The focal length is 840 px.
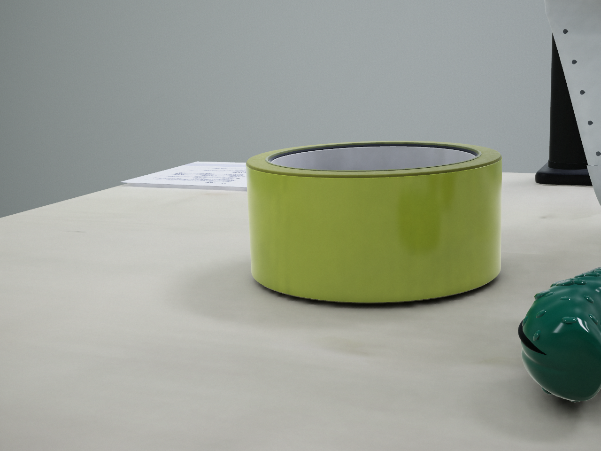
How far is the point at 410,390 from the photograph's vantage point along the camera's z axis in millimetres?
218

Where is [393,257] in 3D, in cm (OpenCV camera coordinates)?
(3.1, 1.1, 28.3)

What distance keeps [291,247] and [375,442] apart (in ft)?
0.373

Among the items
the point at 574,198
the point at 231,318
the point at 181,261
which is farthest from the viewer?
the point at 574,198

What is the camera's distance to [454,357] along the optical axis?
0.788 ft

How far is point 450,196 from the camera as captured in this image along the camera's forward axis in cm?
28.4

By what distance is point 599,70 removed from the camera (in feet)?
0.848

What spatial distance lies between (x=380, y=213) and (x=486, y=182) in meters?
0.043

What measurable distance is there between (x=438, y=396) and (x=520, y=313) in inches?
2.89

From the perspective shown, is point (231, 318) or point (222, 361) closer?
point (222, 361)

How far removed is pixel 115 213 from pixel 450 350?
27.8 centimetres

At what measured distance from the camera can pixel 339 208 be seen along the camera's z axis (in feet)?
0.925

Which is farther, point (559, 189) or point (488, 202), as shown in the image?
point (559, 189)

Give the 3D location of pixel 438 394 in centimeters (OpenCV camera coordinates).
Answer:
(3.6, 4.4, 21.5)

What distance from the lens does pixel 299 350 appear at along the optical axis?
0.251 meters

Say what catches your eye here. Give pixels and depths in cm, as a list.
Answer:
- yellow green tape roll (428, 247): 28.5 cm
- paper sheet (224, 170): 61.1 cm

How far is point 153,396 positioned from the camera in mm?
221

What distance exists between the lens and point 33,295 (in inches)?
12.55
